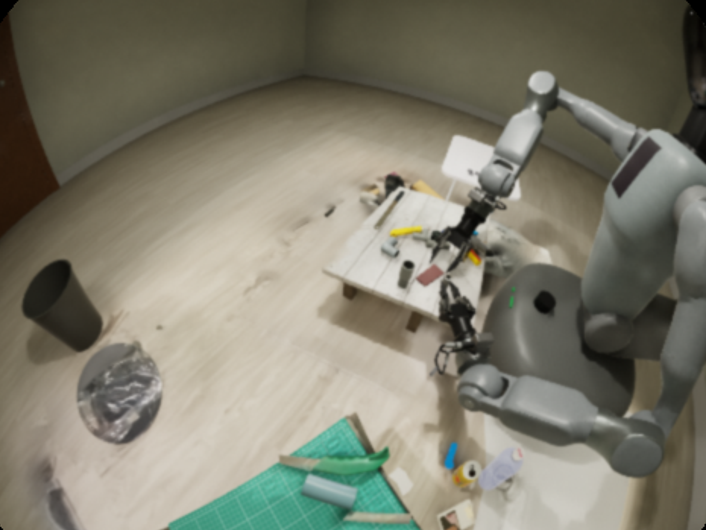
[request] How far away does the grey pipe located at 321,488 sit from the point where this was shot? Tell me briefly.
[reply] Roughly 39.7 cm.
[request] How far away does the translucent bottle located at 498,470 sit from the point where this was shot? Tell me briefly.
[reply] Roughly 51.5 cm.
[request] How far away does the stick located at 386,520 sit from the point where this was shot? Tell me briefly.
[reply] Roughly 38.8 cm.
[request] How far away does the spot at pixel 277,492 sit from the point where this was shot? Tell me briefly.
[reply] Roughly 41.3 cm.
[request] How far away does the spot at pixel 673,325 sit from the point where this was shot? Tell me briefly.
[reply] Roughly 25.8 cm.
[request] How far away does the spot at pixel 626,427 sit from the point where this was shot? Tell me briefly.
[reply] Roughly 27.6 cm.
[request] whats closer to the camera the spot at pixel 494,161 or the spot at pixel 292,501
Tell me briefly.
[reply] The spot at pixel 292,501 is in front.
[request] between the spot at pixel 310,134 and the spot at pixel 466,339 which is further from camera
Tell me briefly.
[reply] The spot at pixel 310,134 is the more distant one.
